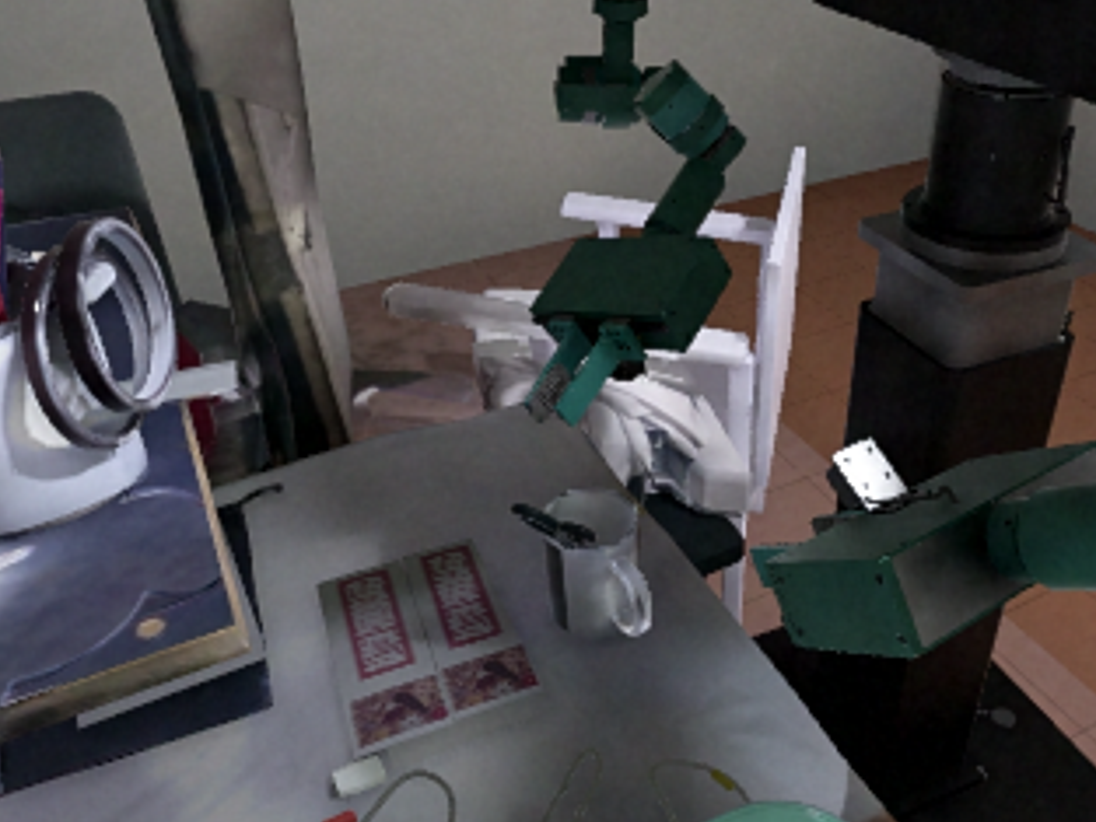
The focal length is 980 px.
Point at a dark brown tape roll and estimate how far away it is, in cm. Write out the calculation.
Position in the image: (99, 383)
Endpoints: (115, 221), (115, 411)
Size in the image = 411 - 221 = 190 px
Real size ~ 9.0 cm
Distance = focal length * real size / size in the image = 980 * 9.0 / 190 = 46.4 cm
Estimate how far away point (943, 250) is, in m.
0.769
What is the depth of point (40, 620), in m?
0.406
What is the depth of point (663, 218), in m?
0.830
